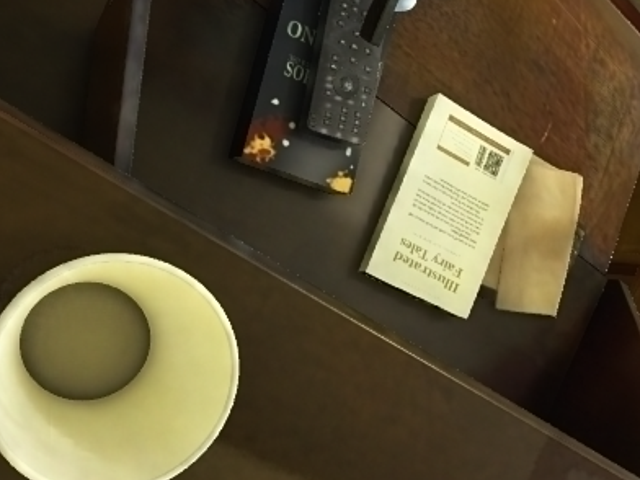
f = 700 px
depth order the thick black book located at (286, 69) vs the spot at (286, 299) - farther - the thick black book located at (286, 69)
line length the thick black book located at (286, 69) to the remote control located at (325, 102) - 0.047 m
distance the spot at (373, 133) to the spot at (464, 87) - 0.132 m
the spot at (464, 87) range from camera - 0.768 m
